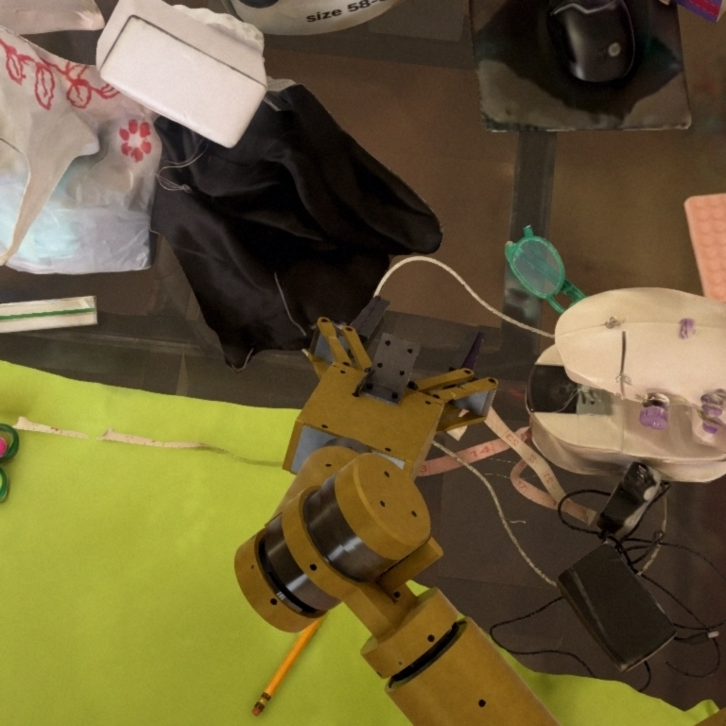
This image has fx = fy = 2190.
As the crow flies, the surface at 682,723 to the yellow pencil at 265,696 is 1 ft.
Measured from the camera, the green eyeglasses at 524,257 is 6 ft away.
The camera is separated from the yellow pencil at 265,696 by 5 ft.
